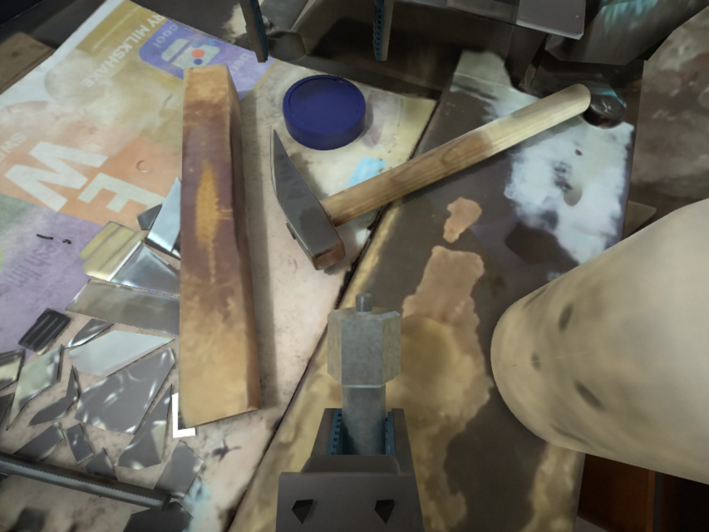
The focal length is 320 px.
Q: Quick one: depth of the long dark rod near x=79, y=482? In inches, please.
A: approx. 7.9 in
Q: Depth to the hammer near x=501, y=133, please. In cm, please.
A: approx. 26.6 cm
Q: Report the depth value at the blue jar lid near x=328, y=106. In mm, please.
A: approx. 309 mm
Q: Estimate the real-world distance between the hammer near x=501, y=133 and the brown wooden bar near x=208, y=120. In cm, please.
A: approx. 25.2 cm
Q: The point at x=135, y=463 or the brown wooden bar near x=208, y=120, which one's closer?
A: the point at x=135, y=463
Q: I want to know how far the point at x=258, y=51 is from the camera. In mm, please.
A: approx. 258 mm
